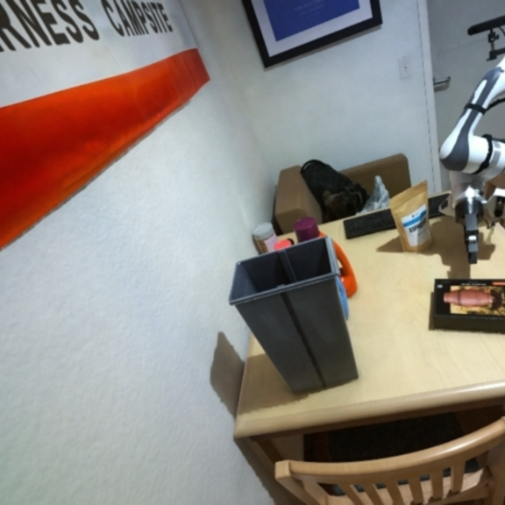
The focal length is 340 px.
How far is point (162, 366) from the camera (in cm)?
67.0
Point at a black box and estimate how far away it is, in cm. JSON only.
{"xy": [456, 313], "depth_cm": 87.1}
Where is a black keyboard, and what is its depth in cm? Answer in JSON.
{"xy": [375, 223], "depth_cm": 137.8}
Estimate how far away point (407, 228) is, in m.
1.143
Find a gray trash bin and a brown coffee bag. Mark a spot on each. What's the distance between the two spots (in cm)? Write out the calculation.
Gray trash bin: pixel (288, 334), depth ≈ 76.1 cm
Brown coffee bag: pixel (416, 209), depth ≈ 113.8 cm
Gap across the image ≈ 53.6 cm
Depth gap = 113.8 - 76.1 = 37.7 cm
Total distance = sqrt(gap across the image^2 + depth gap^2) = sqrt(53.6^2 + 37.7^2) = 65.5 cm
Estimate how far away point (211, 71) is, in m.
1.507
